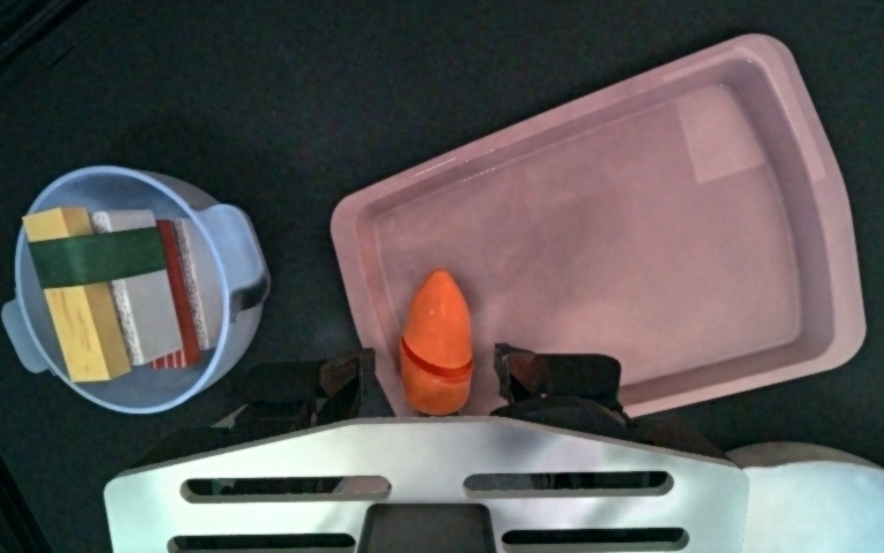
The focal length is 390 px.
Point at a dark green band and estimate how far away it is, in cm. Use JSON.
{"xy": [103, 251], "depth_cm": 16.6}
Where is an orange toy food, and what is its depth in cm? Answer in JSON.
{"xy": [429, 383], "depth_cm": 17.9}
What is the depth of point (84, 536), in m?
0.288
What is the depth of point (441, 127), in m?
0.200
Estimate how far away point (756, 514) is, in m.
0.195
